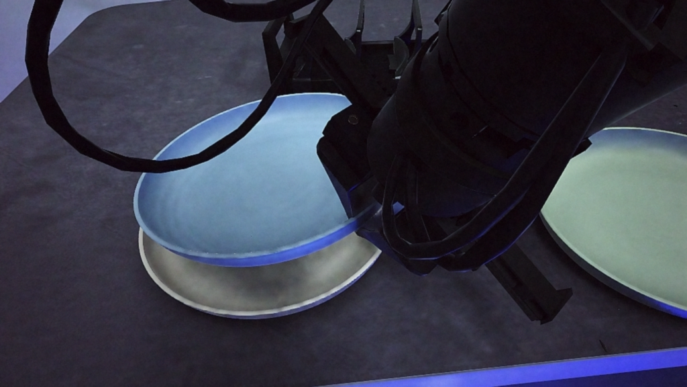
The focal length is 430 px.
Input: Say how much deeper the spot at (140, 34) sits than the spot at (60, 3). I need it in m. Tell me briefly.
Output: 0.613 meters farther.
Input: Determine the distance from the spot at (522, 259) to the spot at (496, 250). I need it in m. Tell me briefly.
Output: About 0.089 meters, straight-line.
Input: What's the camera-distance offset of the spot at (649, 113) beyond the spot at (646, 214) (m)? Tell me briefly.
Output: Depth difference is 0.107 meters.
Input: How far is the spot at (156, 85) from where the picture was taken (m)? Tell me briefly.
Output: Looks like 0.558 meters.
